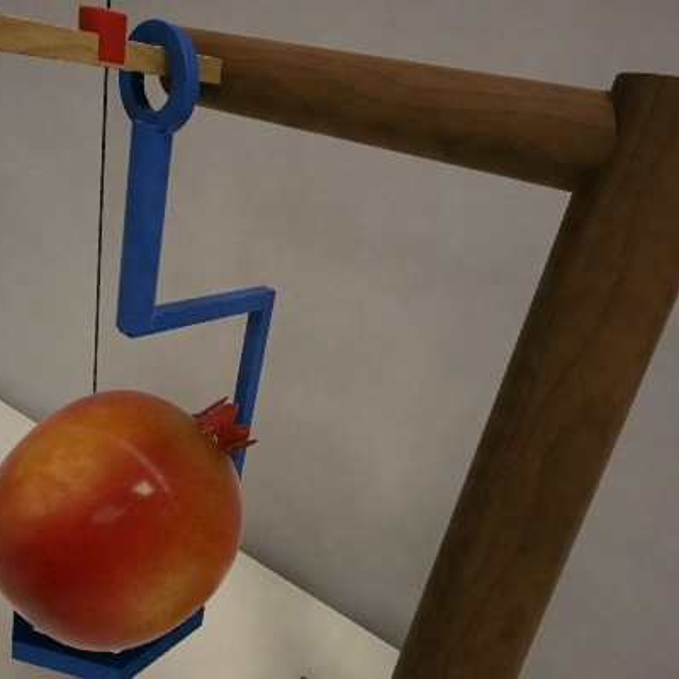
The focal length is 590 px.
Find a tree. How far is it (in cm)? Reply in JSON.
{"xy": [571, 355], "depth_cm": 12.0}
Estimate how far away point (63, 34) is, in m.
0.114
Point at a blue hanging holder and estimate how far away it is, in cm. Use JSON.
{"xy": [141, 296], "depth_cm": 15.6}
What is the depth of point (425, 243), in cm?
26.5
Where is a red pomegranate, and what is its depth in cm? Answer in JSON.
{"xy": [58, 520], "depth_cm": 15.3}
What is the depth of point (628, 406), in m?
0.125
